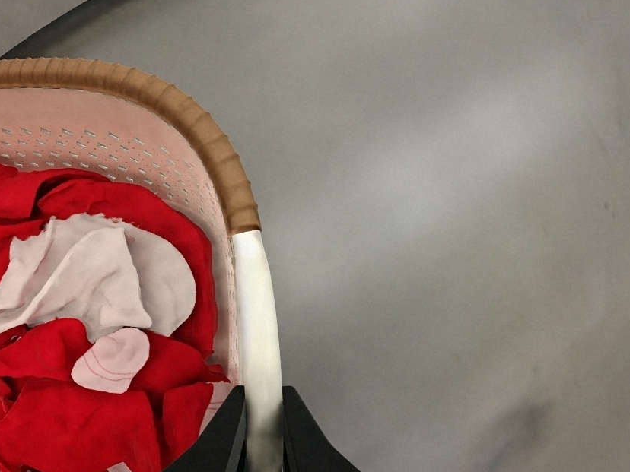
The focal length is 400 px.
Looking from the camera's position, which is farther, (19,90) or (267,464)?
(19,90)

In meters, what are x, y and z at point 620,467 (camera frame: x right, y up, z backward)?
(0.373, -0.284, -0.331)

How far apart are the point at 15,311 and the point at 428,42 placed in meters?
0.402

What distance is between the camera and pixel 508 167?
0.349 m

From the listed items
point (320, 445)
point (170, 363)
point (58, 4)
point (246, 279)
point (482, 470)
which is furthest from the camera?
point (482, 470)

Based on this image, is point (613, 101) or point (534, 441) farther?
point (613, 101)

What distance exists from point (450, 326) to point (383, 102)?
0.204 metres

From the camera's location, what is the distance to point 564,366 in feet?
1.095

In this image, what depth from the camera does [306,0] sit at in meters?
0.345

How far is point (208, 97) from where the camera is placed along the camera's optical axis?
32.2 centimetres

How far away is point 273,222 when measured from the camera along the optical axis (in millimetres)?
316

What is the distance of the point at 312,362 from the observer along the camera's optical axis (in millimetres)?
307

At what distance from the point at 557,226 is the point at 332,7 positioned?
1.014 feet

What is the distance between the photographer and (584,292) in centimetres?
34.6

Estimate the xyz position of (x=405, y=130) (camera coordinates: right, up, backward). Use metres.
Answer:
(0.081, 0.093, -0.340)

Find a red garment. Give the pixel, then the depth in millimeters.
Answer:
[106, 387], 165 millimeters

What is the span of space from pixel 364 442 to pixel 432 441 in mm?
63

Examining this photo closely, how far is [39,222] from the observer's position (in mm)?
187
